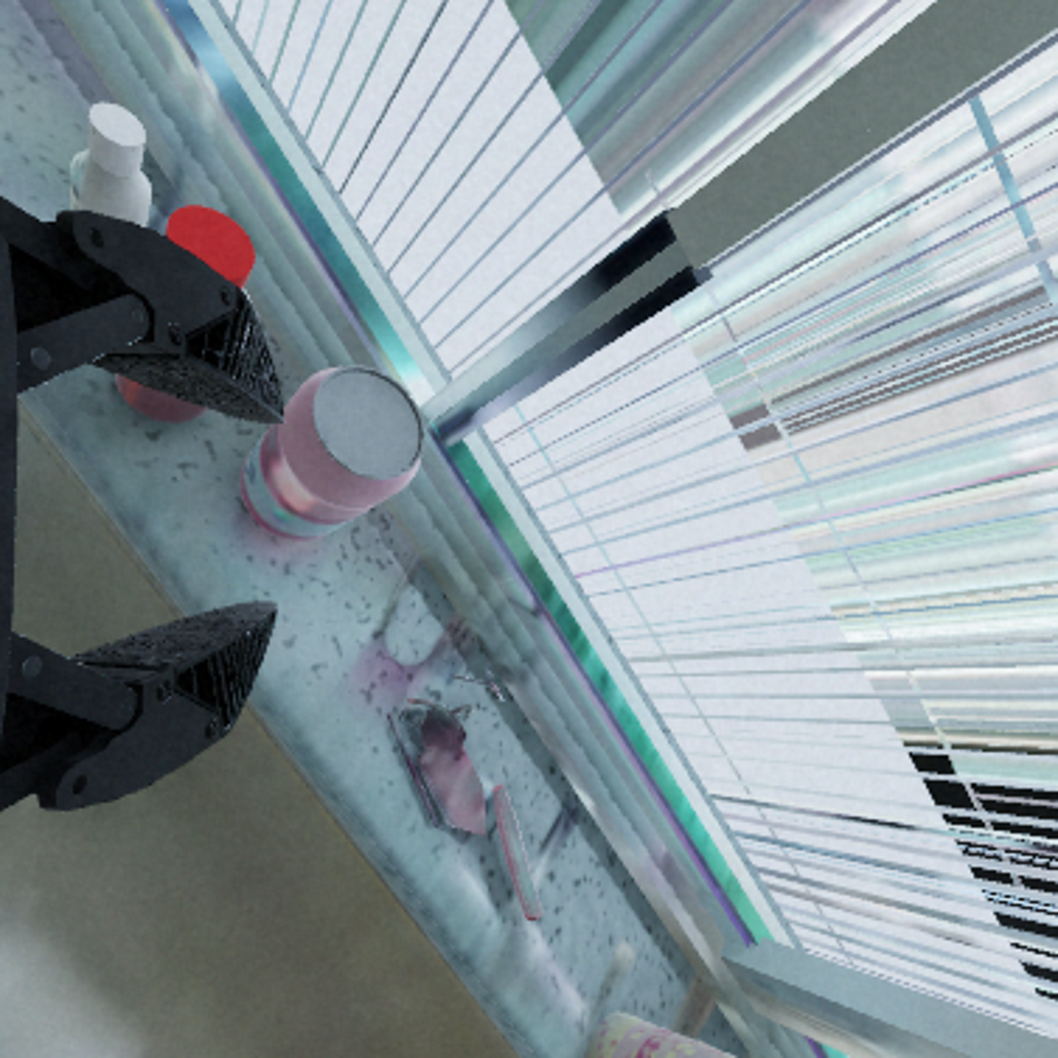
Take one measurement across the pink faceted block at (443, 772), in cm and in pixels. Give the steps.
True size ≈ 7.4 cm
Opposite edges: (434, 701), (450, 824)
Apparent size = √((450 − 434)² + (824 − 701)²) = 124 px
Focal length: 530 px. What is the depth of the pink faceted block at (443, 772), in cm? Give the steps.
Distance = focal length × true size ÷ apparent size = 530 × 7.4 ÷ 124 = 31.6 cm
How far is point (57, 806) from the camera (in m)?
0.092
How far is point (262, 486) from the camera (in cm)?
27.2
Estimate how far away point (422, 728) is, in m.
0.329
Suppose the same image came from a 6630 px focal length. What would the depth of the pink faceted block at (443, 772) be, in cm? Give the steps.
Distance = focal length × true size ÷ apparent size = 6630 × 7.4 ÷ 124 = 395.7 cm
